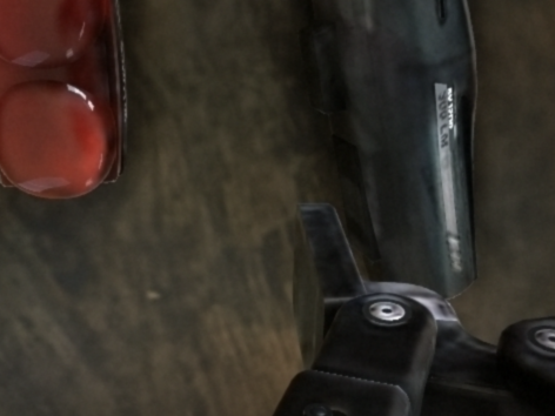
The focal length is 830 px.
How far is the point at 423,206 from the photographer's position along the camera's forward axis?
20.8cm

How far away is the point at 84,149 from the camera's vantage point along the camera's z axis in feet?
0.612

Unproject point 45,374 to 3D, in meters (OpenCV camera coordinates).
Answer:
(-0.072, 0.051, 0.255)

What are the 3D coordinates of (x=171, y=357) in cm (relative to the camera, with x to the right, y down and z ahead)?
(-3.3, 4.6, 25.6)

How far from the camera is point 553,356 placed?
0.321 ft

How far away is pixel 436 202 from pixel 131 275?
0.092 metres

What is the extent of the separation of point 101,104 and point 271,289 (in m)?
0.087

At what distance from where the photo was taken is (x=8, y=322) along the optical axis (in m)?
0.247

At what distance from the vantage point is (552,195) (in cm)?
24.4

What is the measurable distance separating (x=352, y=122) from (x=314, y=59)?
0.72 inches

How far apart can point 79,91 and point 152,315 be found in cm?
8.8

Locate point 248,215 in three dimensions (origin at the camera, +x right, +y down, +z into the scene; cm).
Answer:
(-0.8, 0.2, 23.9)

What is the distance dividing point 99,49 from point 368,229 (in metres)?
0.081

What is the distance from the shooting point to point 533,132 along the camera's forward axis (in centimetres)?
23.6

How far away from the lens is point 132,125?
22.6 cm

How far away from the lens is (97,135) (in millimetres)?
187

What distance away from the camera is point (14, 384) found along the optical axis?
0.255m
